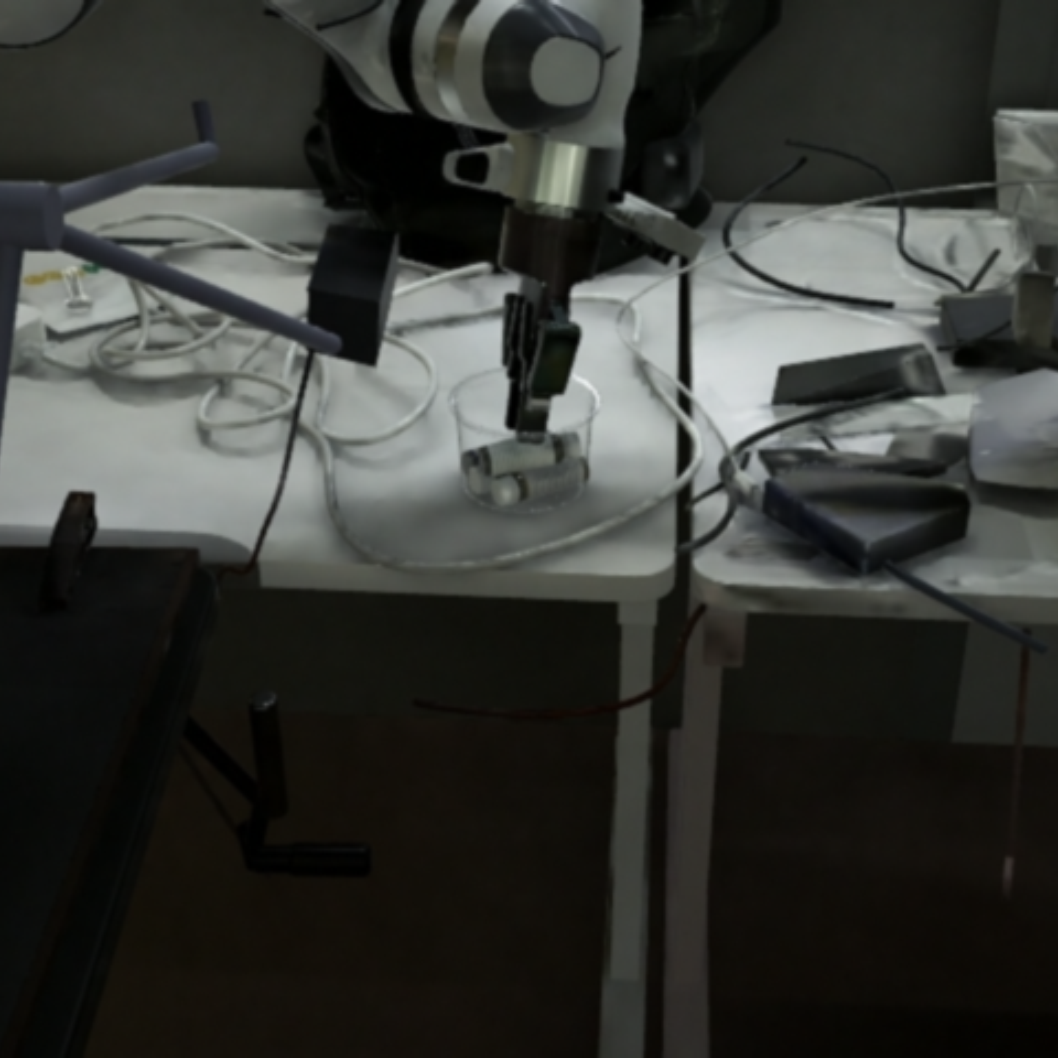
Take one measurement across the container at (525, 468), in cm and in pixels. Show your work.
Physical span ~ 10.1 cm
Opposite edges: (458, 435), (588, 448)
Span in pixels = sqrt((588 - 458)**2 + (448 - 435)**2) = 131 px
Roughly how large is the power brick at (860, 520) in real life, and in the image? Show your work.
Physical span ~ 15.4 cm
Opposite edges: (763, 505), (965, 537)
Span in pixels = sqrt((965 - 763)**2 + (537 - 505)**2) = 205 px
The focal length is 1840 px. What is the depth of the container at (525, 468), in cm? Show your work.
Distance = focal length * physical span / span in pixels = 1840 * 10.1 / 131 = 141.9 cm
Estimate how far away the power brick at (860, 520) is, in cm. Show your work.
Distance = focal length * physical span / span in pixels = 1840 * 15.4 / 205 = 138.2 cm
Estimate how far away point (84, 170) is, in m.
2.038
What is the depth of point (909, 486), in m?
1.412
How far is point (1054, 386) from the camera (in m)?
1.569
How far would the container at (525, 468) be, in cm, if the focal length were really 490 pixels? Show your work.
Distance = focal length * physical span / span in pixels = 490 * 10.1 / 131 = 37.8 cm
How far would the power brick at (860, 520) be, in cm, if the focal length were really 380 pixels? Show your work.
Distance = focal length * physical span / span in pixels = 380 * 15.4 / 205 = 28.5 cm
